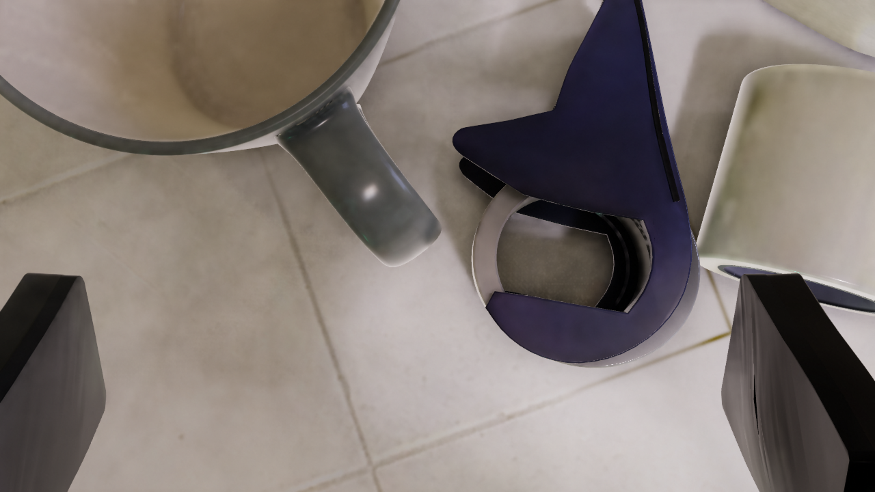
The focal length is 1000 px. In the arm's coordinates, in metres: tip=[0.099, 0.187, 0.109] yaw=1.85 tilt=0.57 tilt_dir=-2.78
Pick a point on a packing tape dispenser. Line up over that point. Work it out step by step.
Packing tape dispenser: at (582, 149)
Spot straight below the gripper: (454, 297)
Gap right in the image ≈ 0.031 m
Gap up in the image ≈ 0.033 m
Image right, in the arm's axes = (cos(yaw), sin(yaw)) = (cos(1.85), sin(1.85)) = (-0.276, 0.961)
Image up, in the arm's axes = (-sin(yaw), cos(yaw)) = (-0.961, -0.276)
Move = gap right × image right + gap up × image up = 0.031 × (-0.276, 0.961) + 0.033 × (-0.961, -0.276) = (-0.040, 0.021) m
Goal = tip + move = (0.099, 0.187) + (-0.040, 0.021) = (0.059, 0.208) m
Distance to move = √((-0.040)² + 0.021²) = 0.045 m
Already lined up (within 0.02 m)? 0.045 ≥ 0.02, so no
